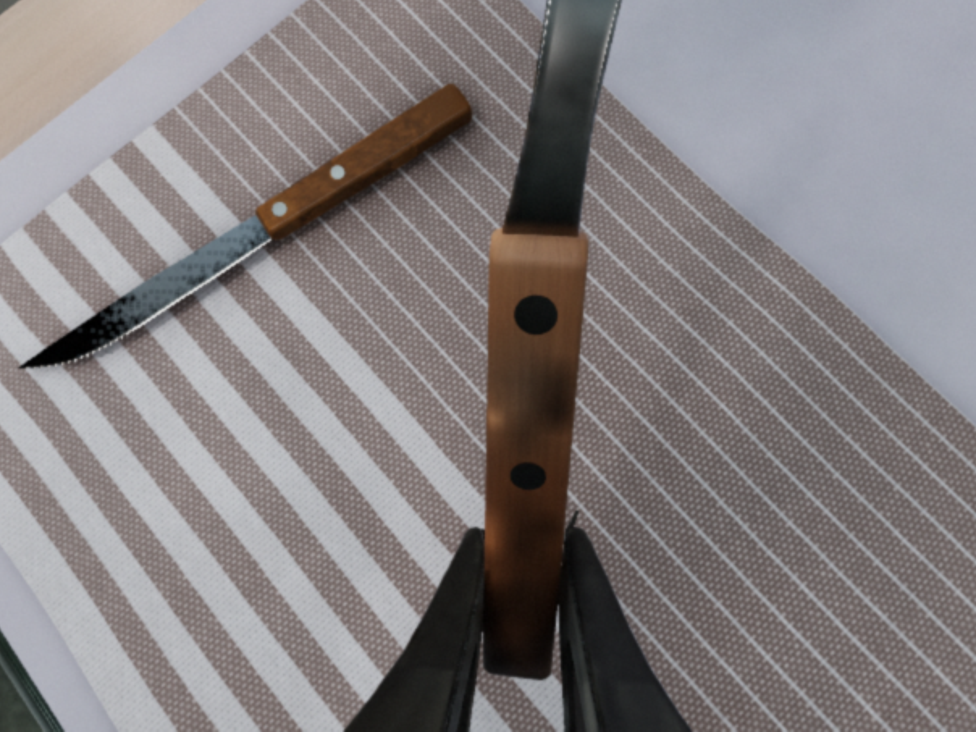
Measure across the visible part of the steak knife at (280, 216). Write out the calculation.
Real size: about 19.6 cm
Edge pixels: (48, 366), (465, 98)
Size in pixels = sqrt((465 - 48)^2 + (366 - 98)^2) = 496 px
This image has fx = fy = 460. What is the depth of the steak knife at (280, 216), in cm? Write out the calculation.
Depth = focal length * real size / size in pixels = 460 * 19.6 / 496 = 18.2 cm
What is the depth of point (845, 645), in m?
0.16
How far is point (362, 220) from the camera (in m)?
0.19
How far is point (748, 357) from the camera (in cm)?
17.9
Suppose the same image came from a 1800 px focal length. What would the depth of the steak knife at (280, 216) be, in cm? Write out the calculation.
Depth = focal length * real size / size in pixels = 1800 * 19.6 / 496 = 71.1 cm
